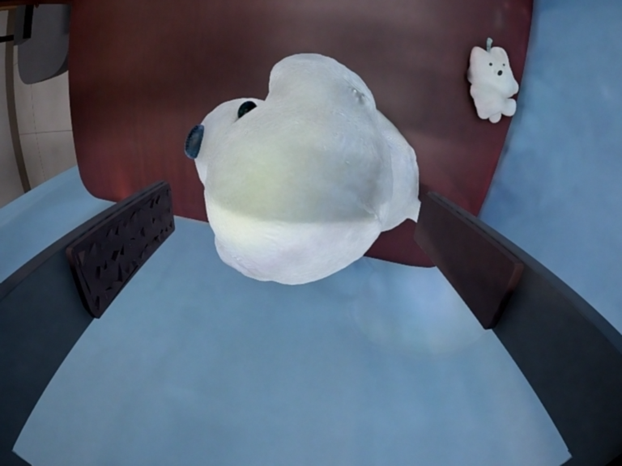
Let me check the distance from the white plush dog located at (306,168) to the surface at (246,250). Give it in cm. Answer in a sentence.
As the crow flies, the white plush dog located at (306,168) to the surface at (246,250) is 3.9 cm.
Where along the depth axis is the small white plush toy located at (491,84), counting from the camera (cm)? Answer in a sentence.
In this image, the depth of the small white plush toy located at (491,84) is roughly 18.3 cm.
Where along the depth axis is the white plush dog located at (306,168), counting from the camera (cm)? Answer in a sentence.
The depth of the white plush dog located at (306,168) is 8.6 cm.
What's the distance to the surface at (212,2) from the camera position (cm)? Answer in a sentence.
From the look of it, the surface at (212,2) is 19.7 cm from the camera.
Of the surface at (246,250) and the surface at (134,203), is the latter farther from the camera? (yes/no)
no
